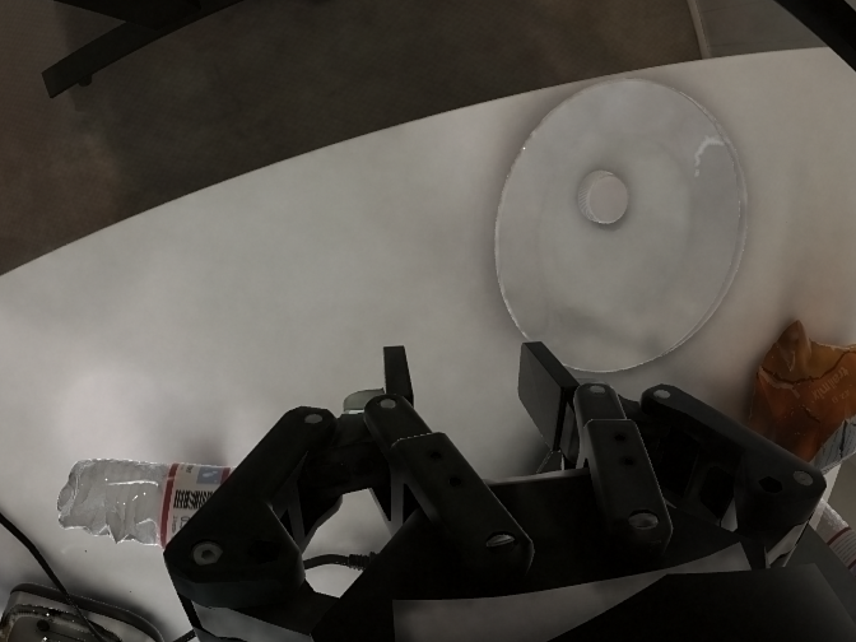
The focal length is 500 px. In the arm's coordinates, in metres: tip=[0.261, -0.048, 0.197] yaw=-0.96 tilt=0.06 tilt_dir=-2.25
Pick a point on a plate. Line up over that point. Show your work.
Plate: pixel (665, 261)
Going straight down, the gripper lands at: (420, 272)
Offset right in the image: about 0.154 m
Offset up in the image: about 0.006 m
Image right, in the arm's axes = (cos(yaw), sin(yaw)) = (cos(-0.96), sin(-0.96)) = (0.574, -0.819)
Image up, in the arm's axes = (-sin(yaw), cos(yaw)) = (0.819, 0.574)
Move = offset right * image right + offset up * image up = 0.154 * (0.574, -0.819) + 0.006 * (0.819, 0.574) = (0.093, -0.123) m
New position = tip + move = (0.261, -0.048) + (0.093, -0.123) = (0.354, -0.171) m
Distance to move = sqrt(0.093^2 + (-0.123)^2) = 0.154 m
Lined up to begin with (within 0.02 m)? 0.154 >= 0.02, so no
